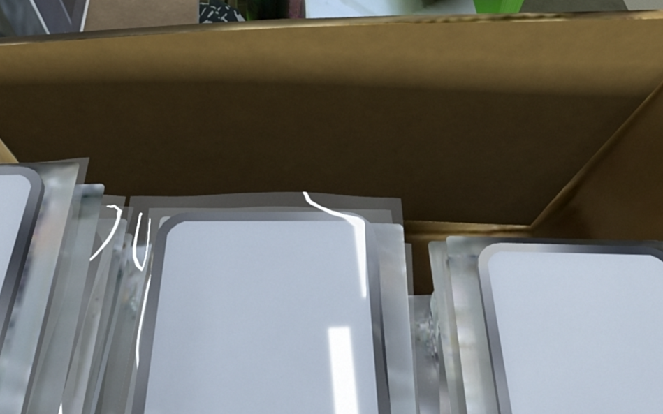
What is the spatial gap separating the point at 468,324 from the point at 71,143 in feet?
0.881

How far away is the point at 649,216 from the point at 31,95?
347mm

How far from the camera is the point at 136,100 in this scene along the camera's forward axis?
0.309 m

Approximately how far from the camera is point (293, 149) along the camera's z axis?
35.2cm

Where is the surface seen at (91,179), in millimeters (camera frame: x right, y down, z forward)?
(-169, -19, 370)

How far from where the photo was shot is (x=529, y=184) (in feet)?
1.246

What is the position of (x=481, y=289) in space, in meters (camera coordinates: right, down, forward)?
(0.057, 0.032, 0.210)

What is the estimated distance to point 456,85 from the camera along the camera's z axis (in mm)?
298

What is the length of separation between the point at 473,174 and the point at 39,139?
0.928 ft

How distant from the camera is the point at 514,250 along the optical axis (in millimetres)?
220

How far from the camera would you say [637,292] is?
21.2 centimetres

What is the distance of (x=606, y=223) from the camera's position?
1.102ft

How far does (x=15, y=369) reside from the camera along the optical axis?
0.513 ft

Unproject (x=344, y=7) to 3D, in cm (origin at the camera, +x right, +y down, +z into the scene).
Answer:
(2.3, -39.2, 108.4)

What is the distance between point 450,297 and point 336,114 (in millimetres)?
144

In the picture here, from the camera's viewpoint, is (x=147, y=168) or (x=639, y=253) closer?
(x=639, y=253)

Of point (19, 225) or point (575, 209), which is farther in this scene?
point (575, 209)

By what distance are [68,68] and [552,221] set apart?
0.330 meters

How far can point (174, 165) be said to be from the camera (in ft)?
1.190

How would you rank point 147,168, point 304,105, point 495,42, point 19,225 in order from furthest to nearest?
point 147,168 → point 304,105 → point 495,42 → point 19,225

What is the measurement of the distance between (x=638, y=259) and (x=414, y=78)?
5.48 inches

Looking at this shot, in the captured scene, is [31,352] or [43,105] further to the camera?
[43,105]

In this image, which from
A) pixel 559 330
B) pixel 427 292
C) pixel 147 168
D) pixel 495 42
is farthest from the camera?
pixel 427 292
